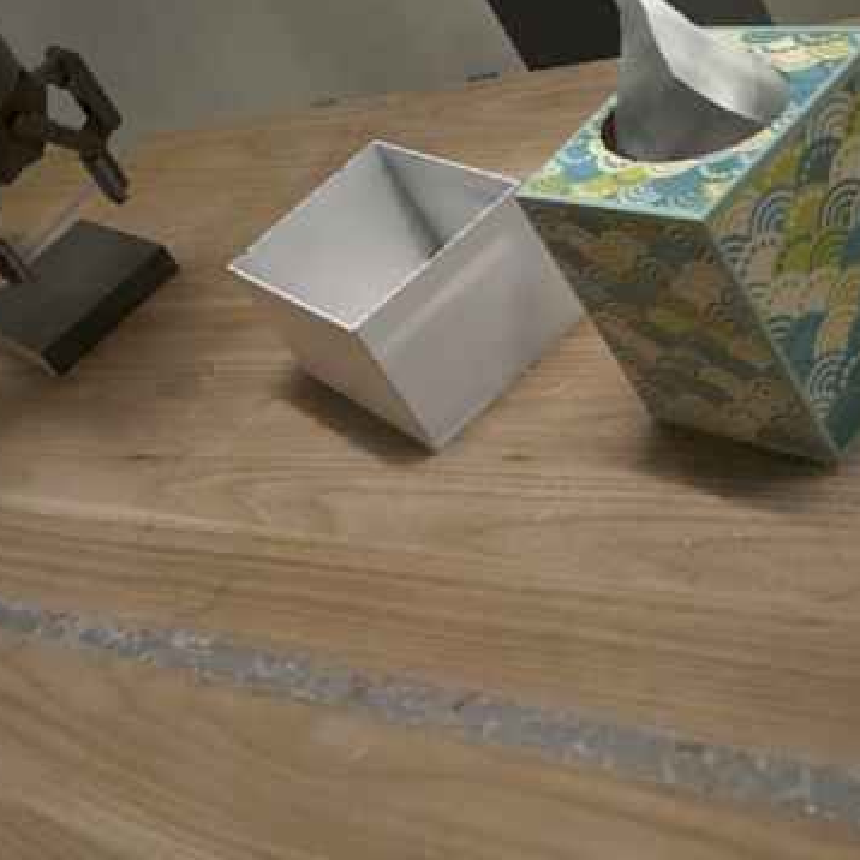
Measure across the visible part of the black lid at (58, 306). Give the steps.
Actual size ≈ 11.9 cm
Opposite edges: (11, 350), (136, 236)
Size in the image = √((136 - 11)² + (350 - 236)²) = 169 px
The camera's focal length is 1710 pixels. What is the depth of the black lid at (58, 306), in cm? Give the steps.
Distance from the camera = focal length · actual size / size in the image = 1710 · 11.9 / 169 = 120.4 cm
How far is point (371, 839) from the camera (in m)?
0.652
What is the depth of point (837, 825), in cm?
54.1
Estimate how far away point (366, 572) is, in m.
0.786
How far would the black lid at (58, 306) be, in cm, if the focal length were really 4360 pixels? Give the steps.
Distance from the camera = focal length · actual size / size in the image = 4360 · 11.9 / 169 = 307.0 cm
